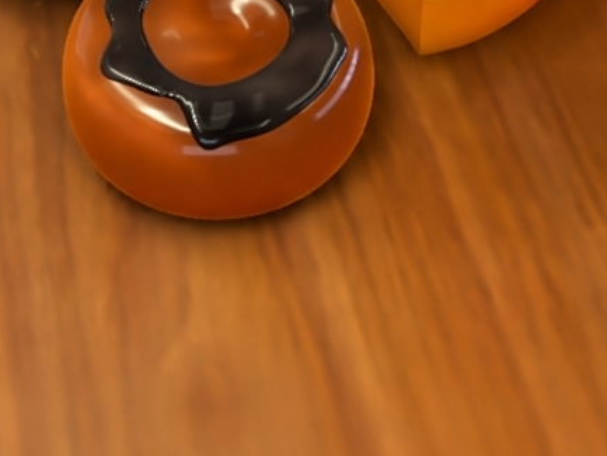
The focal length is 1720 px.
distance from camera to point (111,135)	31.7 cm
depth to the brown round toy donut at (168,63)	32.0 cm
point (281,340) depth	31.2 cm
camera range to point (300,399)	30.4 cm
